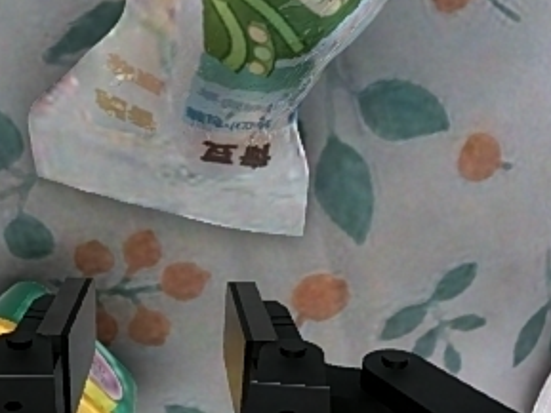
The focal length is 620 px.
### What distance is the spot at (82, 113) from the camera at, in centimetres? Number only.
22.1

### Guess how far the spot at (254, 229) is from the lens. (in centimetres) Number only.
26.6

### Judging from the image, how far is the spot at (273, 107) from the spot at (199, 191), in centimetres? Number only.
5.5

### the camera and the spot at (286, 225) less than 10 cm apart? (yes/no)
No.

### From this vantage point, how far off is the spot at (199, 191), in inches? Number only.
9.7

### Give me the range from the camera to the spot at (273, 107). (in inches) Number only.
8.2

